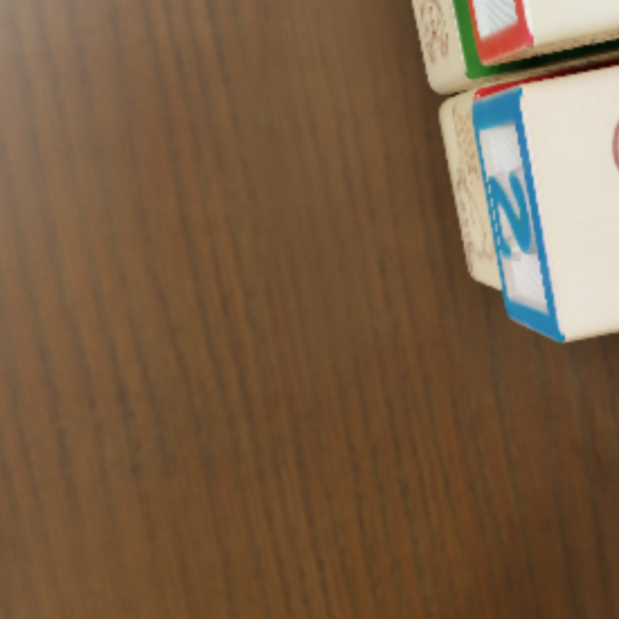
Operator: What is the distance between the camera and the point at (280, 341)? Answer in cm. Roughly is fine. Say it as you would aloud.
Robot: Twenty-one centimetres.
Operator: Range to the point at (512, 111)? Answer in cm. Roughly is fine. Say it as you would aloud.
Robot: Fifteen centimetres.
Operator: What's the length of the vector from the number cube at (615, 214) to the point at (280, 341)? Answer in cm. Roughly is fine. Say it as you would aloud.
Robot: Seven centimetres.
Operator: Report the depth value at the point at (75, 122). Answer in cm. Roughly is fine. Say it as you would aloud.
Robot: Twenty centimetres.
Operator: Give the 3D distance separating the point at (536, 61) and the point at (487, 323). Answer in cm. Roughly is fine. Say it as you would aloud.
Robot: Five centimetres.
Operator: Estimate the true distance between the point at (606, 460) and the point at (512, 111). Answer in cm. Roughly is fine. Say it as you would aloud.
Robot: Eight centimetres.
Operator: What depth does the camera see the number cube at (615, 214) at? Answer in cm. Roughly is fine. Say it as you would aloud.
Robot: Fifteen centimetres.
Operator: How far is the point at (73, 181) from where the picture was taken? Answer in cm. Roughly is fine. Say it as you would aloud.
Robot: Twenty centimetres.
